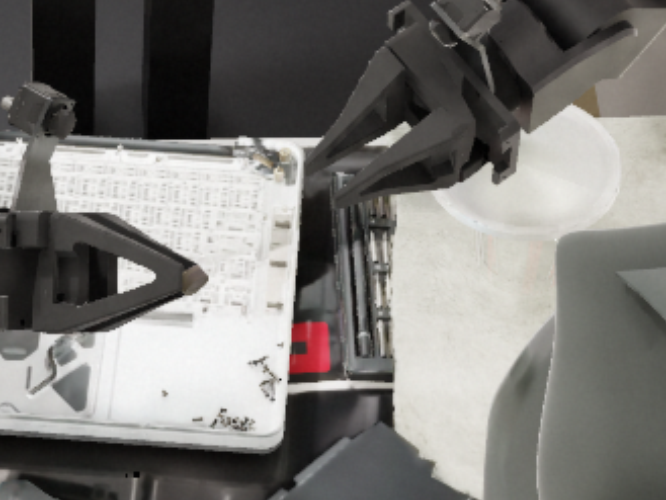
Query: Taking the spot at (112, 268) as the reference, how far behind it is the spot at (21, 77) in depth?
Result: 92 centimeters
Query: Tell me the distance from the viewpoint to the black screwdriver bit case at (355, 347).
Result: 186 centimeters
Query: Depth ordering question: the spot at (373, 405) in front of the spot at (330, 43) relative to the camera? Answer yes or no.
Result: yes
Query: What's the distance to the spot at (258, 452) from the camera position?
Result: 181 centimeters
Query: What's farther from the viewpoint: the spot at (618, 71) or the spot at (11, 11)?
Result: the spot at (11, 11)
